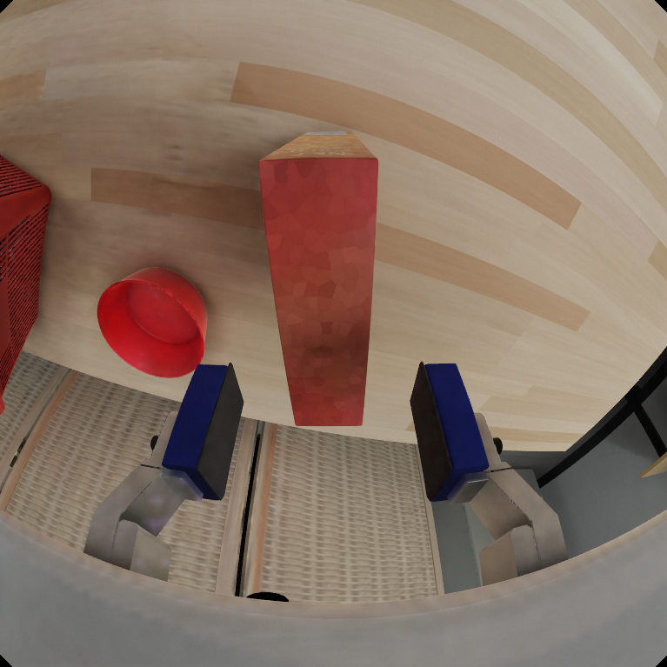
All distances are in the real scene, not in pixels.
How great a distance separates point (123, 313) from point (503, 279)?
1.299 ft

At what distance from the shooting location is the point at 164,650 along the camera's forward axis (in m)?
0.027

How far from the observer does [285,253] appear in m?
0.098

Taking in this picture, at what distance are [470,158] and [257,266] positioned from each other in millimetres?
206

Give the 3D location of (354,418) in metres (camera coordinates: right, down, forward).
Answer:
(0.010, 0.042, 0.152)

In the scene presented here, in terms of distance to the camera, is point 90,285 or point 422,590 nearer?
point 90,285

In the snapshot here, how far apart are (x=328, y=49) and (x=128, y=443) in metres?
0.551

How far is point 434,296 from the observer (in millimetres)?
299

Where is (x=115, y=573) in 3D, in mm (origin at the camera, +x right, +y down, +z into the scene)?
(-40, 44, 37)

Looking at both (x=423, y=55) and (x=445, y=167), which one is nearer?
(x=423, y=55)

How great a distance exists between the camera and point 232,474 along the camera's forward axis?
1.416 feet

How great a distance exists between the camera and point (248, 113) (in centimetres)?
19.3

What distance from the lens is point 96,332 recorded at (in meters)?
0.323

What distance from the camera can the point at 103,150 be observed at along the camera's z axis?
7.69 inches

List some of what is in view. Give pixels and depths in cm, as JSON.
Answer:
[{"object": "red bowl", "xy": [160, 323], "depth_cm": 31.3}]

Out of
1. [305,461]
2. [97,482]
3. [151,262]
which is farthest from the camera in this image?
[305,461]

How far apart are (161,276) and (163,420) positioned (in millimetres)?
315

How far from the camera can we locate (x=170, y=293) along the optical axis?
239 millimetres
